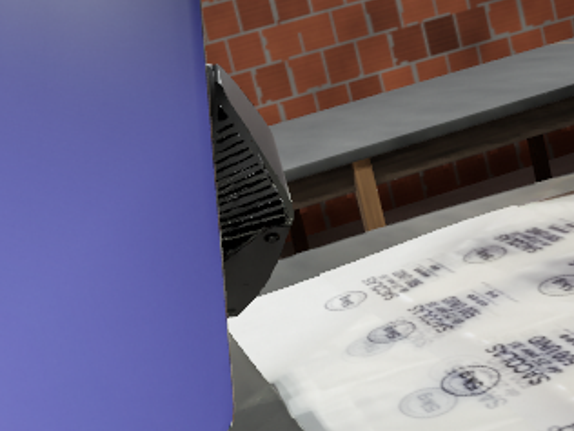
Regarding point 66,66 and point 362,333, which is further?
point 362,333

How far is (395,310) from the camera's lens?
1335 millimetres

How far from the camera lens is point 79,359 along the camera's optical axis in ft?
0.606

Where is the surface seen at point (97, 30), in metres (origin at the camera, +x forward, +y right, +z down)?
(0.199, -0.046, -0.045)

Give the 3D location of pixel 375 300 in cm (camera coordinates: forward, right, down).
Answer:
(139.2, 13.6, 13.4)

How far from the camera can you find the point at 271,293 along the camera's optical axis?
1.550 metres

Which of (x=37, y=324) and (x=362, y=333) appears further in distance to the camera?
(x=362, y=333)

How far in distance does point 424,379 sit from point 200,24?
3.092 feet

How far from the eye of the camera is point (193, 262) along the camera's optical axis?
0.635 ft

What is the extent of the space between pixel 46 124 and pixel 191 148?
0.113ft

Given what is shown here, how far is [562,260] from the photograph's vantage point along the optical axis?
134.3 cm

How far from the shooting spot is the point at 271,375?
3.986ft

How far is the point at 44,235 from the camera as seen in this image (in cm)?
18.7

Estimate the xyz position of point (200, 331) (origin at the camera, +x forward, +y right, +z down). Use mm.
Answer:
(191, -20, 26)

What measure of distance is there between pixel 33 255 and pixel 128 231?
2.2 centimetres

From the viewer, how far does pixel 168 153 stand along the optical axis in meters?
0.197

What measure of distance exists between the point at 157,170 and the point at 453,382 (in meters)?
0.925

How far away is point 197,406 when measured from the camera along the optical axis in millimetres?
188

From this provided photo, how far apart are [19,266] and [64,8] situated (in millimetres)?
63

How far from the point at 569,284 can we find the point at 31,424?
45.93 inches
